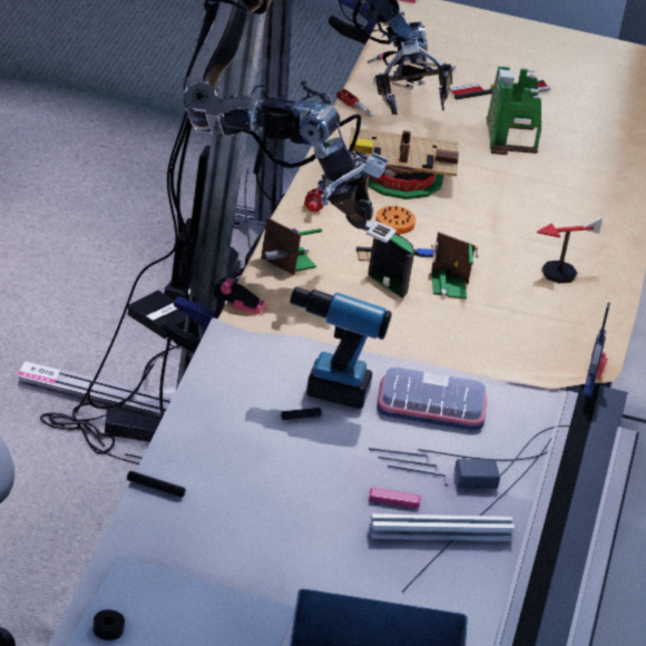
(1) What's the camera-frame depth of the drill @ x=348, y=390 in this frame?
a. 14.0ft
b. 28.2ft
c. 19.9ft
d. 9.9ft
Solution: a. 14.0ft
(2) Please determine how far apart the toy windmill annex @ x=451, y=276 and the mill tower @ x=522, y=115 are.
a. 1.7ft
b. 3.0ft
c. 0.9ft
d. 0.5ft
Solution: a. 1.7ft
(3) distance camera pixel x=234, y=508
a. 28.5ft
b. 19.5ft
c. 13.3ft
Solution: c. 13.3ft
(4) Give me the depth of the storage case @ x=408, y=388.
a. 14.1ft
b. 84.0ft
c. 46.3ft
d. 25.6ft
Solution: a. 14.1ft
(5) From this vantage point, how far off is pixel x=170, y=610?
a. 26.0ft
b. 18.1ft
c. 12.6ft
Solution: c. 12.6ft
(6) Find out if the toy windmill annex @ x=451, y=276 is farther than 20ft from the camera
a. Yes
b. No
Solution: b. No
